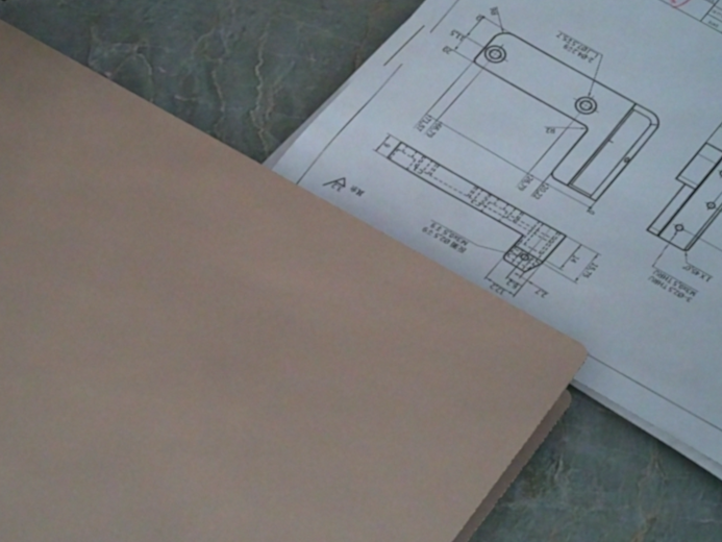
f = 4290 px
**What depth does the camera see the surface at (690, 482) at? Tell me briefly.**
It's 1.5 metres away.

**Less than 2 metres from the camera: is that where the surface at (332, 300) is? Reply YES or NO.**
YES

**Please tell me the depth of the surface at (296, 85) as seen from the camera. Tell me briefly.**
The surface at (296, 85) sits about 1.6 metres away.

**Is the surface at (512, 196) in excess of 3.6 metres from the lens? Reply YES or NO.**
NO

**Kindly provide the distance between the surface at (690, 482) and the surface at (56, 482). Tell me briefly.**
0.2 metres or so.

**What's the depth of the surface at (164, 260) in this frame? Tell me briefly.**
1.5 metres, roughly.

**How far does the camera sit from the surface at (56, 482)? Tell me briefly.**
Somewhere near 1.5 metres.

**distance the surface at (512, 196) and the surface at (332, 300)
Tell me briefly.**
Around 0.1 metres.

